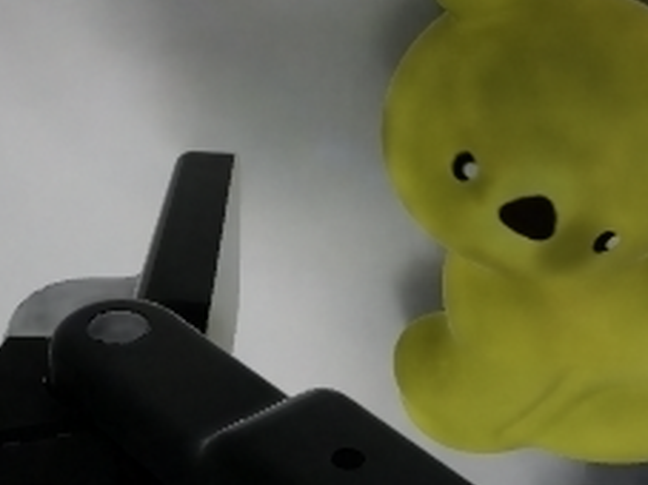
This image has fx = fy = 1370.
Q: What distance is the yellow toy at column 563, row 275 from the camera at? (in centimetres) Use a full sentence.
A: From where the picture was taken, the yellow toy at column 563, row 275 is about 19.4 centimeters away.
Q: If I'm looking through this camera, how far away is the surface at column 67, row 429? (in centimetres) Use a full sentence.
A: Looking through the camera, the surface at column 67, row 429 is about 11.4 centimeters away.
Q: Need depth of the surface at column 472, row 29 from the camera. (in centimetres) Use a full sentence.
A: Looking through the camera, the surface at column 472, row 29 is about 18.3 centimeters away.
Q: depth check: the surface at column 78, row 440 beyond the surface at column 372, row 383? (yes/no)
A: no
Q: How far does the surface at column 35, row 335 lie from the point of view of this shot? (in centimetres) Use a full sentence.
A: The surface at column 35, row 335 appears at a camera distance of 12.7 centimeters.
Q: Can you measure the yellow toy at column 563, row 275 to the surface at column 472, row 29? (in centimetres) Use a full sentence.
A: The direct distance between the yellow toy at column 563, row 275 and the surface at column 472, row 29 works out to 3.8 centimeters.
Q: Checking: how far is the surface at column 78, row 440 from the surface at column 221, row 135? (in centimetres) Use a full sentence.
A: The distance from the surface at column 78, row 440 to the surface at column 221, row 135 is 11.3 centimeters.
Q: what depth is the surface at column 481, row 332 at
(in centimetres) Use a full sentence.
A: The range from the camera to the surface at column 481, row 332 is 20.7 centimeters.
